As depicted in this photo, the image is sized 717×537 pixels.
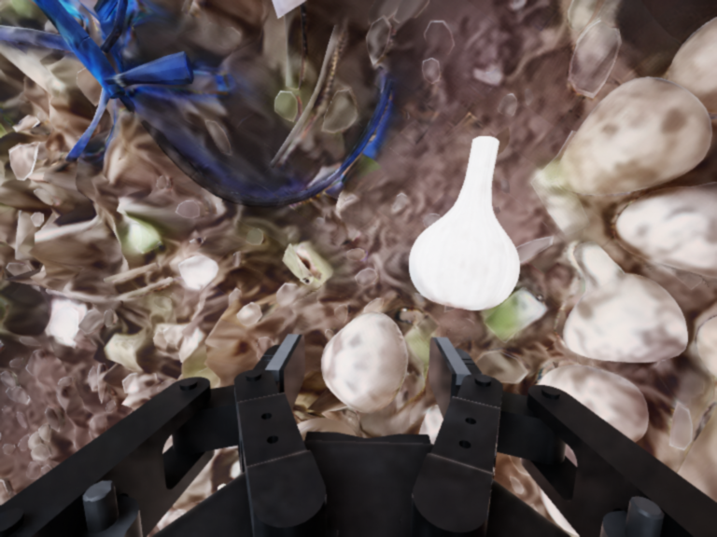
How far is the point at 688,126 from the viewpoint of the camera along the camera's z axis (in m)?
0.122

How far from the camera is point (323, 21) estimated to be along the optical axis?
6.43 inches

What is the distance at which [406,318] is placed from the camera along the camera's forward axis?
0.638 ft

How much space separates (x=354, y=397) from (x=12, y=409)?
0.222 meters

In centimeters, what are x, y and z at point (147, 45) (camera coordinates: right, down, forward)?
(-8.8, -9.3, 14.1)

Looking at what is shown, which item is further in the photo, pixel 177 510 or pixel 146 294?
pixel 177 510

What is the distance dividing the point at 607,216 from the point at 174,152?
0.681 feet

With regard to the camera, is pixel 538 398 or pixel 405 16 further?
pixel 405 16

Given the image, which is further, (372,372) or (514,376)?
(514,376)

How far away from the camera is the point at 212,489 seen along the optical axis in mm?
194

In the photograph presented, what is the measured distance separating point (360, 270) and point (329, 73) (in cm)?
10.2

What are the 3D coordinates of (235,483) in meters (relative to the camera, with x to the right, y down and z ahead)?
(-0.025, 0.044, 0.070)

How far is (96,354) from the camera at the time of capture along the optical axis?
0.192m

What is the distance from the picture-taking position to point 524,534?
0.194 feet

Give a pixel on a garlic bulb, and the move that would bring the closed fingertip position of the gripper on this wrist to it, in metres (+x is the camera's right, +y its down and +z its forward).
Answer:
(363, 354), offset (-0.002, -0.004, -0.011)

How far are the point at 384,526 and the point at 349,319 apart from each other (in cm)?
12.6

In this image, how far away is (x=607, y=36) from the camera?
0.494 ft

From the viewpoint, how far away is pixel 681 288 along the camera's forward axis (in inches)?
5.65
